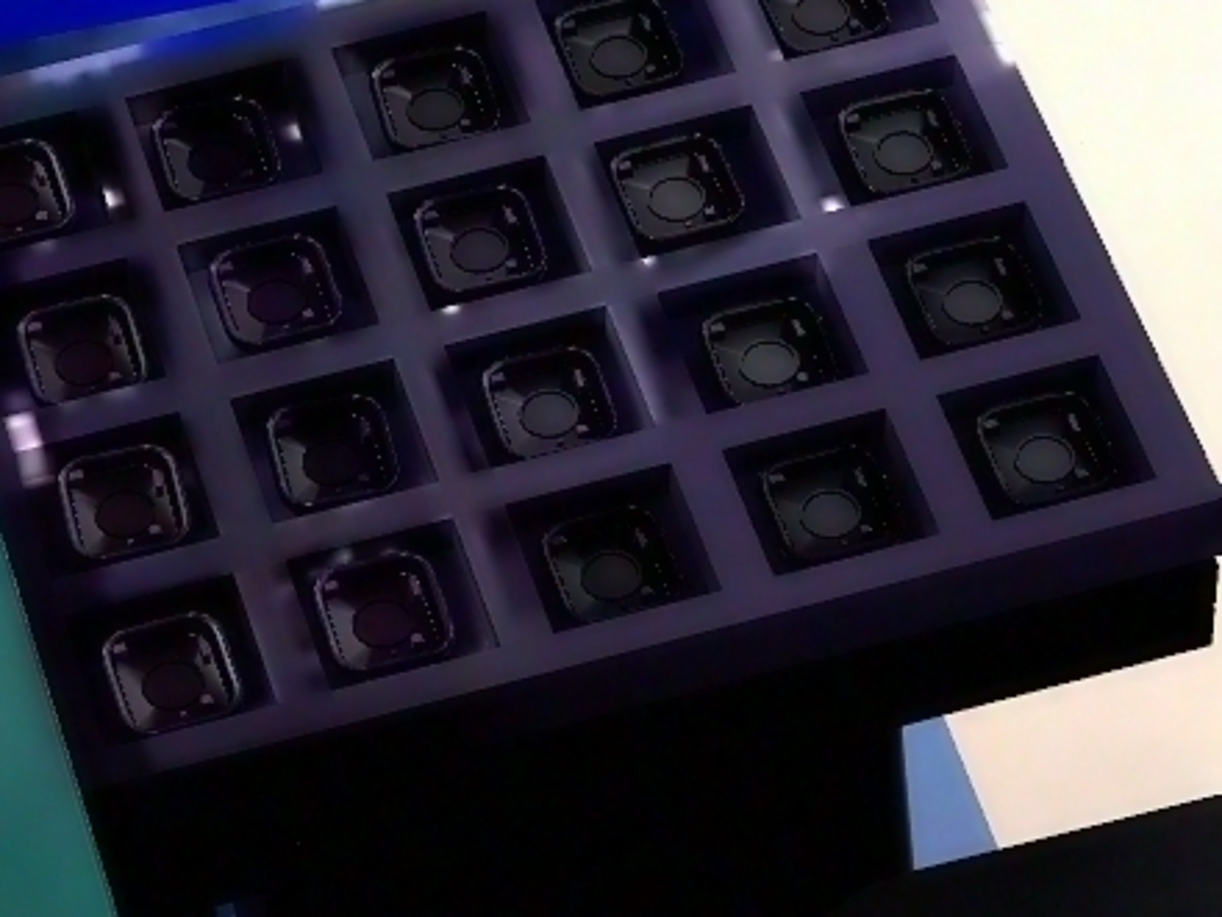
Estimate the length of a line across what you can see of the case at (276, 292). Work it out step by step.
Real size: about 4.8 cm
Edge pixels: (217, 308), (335, 278)
Size in the image = sqrt((335 - 217)^2 + (308 - 278)^2) = 122 px
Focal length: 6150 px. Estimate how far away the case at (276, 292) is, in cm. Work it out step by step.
Distance = focal length * real size / size in the image = 6150 * 4.8 / 122 = 242.0 cm
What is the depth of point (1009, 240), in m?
2.391
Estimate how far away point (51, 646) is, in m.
2.259
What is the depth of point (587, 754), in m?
2.277
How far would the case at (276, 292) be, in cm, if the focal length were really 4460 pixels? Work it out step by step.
Distance = focal length * real size / size in the image = 4460 * 4.8 / 122 = 175.5 cm
